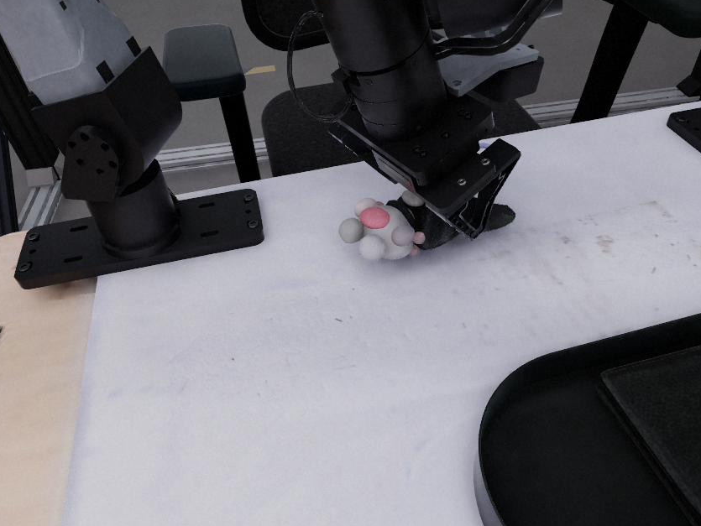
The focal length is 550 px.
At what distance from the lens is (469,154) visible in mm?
351

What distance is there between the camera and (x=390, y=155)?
13.80 inches

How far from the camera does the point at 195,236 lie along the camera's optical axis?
46.2 cm

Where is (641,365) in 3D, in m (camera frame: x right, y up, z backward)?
(0.179, -0.063, -0.335)

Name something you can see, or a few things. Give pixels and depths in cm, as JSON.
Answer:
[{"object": "office chair", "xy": [678, 12], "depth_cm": 62.7}, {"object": "plush toy", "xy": [414, 221], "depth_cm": 41.7}]

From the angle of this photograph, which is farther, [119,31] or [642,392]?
[119,31]

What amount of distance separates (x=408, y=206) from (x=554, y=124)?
1.498 m

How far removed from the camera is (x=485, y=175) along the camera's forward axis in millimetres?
344

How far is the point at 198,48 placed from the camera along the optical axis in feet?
2.165

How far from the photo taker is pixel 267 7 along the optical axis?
989mm

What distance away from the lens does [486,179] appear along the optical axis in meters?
0.347

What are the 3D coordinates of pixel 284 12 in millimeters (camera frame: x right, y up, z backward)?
(-121, 457, -1010)

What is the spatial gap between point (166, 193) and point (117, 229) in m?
0.047

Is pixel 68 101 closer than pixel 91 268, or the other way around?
pixel 68 101

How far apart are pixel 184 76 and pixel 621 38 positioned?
1.891 ft

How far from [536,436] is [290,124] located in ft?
2.578

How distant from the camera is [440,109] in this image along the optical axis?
0.348 m

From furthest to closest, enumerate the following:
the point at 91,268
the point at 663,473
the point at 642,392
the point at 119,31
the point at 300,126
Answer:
the point at 300,126, the point at 91,268, the point at 119,31, the point at 642,392, the point at 663,473
